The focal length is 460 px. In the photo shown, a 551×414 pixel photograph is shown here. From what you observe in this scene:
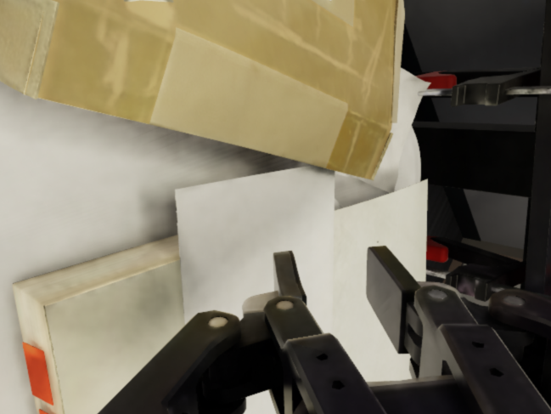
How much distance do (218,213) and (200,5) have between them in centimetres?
11.5

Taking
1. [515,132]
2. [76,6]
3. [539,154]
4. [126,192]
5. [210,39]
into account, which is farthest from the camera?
[515,132]

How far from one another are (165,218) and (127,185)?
36 mm

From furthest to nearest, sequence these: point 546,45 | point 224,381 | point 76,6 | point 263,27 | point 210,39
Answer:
point 546,45 > point 263,27 > point 210,39 > point 76,6 > point 224,381

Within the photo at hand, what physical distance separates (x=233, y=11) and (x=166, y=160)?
10.2 cm

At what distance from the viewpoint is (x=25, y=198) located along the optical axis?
23.3cm

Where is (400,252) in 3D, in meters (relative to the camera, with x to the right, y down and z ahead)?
(0.116, 0.042, 0.431)

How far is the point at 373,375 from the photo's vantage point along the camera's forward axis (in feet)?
1.404

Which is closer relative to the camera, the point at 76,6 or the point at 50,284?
the point at 76,6

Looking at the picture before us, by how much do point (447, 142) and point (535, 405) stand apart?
57.7cm

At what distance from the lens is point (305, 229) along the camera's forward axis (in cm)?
33.3

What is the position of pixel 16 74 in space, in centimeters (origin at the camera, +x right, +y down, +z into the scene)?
(-10.1, -5.2, 17.6)

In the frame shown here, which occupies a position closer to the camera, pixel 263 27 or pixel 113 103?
pixel 113 103

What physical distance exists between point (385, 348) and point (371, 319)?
0.151 feet

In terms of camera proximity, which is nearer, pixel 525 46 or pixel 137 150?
pixel 137 150

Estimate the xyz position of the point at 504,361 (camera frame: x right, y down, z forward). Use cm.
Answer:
(4.5, 3.1, 9.3)

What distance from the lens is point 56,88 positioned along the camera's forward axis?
185 millimetres

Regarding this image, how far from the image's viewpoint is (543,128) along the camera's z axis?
0.425 metres

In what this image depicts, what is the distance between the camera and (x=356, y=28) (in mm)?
312

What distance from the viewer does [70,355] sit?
221 millimetres

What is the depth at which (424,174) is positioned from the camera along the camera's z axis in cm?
65.2

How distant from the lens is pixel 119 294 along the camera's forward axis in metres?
0.236

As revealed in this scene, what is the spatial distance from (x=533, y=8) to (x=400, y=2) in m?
1.250
